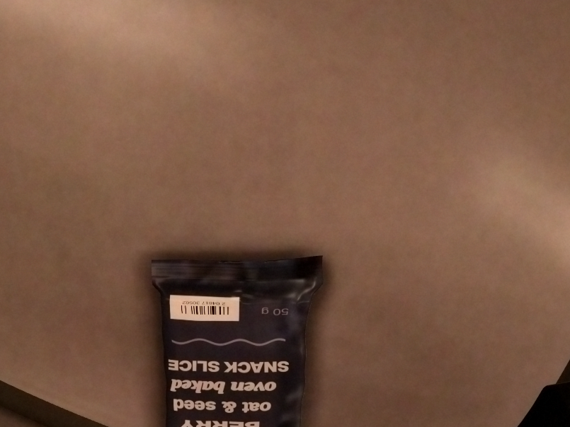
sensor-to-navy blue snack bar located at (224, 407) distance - 18 cm
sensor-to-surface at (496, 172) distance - 20 cm
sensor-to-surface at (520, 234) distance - 20 cm
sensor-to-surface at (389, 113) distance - 19 cm
